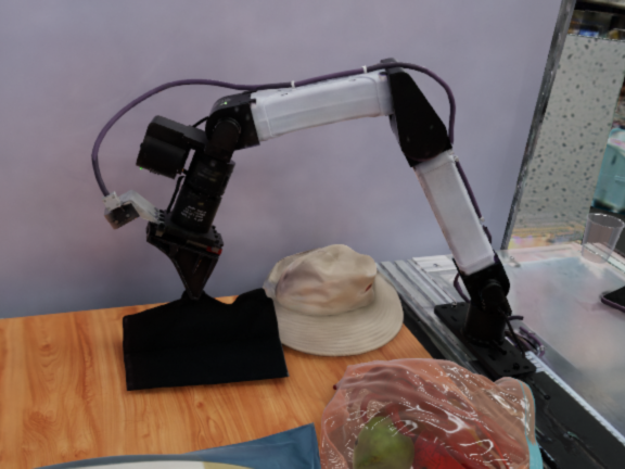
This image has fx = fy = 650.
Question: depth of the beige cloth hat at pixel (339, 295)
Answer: 1016 mm

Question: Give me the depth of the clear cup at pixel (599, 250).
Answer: 1364 mm

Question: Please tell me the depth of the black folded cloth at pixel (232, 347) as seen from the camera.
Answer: 950 mm

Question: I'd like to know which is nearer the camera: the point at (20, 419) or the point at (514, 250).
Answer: the point at (20, 419)

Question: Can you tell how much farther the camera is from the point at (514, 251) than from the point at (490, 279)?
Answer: 453 mm

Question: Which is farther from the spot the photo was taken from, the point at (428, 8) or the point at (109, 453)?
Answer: the point at (428, 8)

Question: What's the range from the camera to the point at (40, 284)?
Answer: 1072 mm

